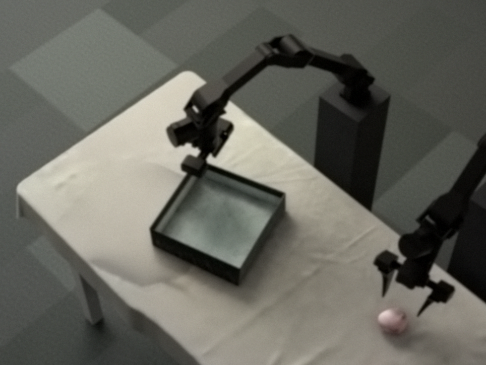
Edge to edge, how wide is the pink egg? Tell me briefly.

A gripper closing on the pink egg needs an opening of about 0.07 meters.

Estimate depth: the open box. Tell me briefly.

From where the picture was taken, the open box is about 2.42 meters away.

